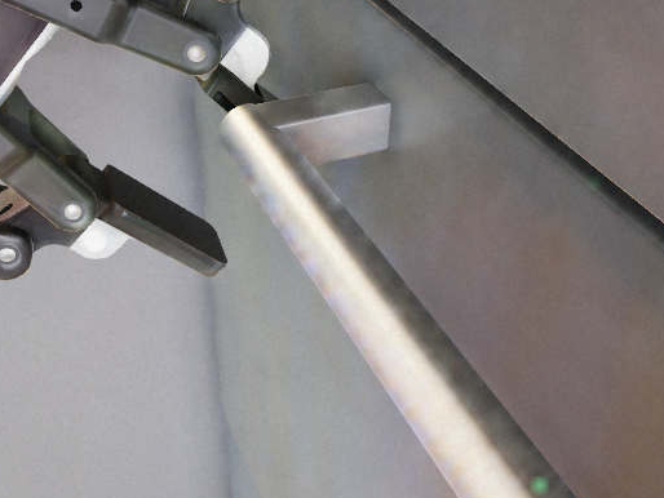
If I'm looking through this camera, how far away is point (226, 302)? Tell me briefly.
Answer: Its depth is about 41.0 centimeters.
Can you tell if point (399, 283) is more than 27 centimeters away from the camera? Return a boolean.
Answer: false
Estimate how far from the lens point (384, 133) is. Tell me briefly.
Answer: Maybe 19.7 centimeters.
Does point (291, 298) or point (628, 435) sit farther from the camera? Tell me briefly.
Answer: Probably point (291, 298).
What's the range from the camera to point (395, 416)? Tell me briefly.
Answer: Roughly 23.9 centimeters from the viewpoint.
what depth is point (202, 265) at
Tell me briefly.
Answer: Maybe 23.6 centimeters.
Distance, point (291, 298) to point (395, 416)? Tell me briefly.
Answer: Best guess: 8.0 centimeters.
